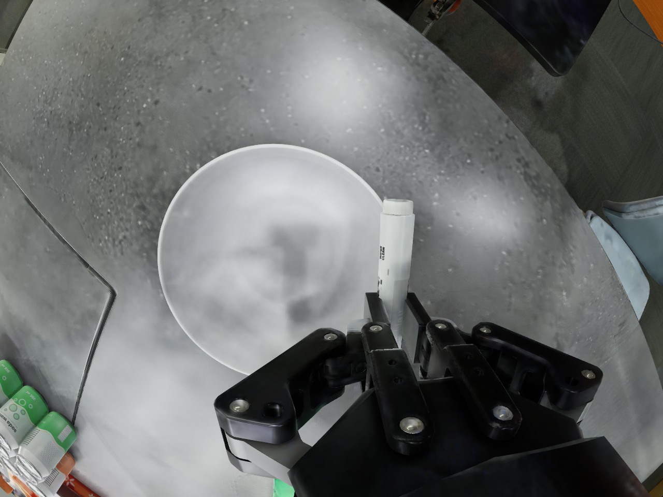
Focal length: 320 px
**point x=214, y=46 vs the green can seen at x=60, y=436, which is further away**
The green can seen at x=60, y=436.

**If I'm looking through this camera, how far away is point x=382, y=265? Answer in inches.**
6.0in.

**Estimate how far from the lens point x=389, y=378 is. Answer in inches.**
3.4in.

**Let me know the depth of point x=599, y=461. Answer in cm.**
3.0cm.

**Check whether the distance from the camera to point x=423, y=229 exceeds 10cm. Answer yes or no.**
Yes.

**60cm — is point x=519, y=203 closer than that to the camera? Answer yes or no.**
Yes.

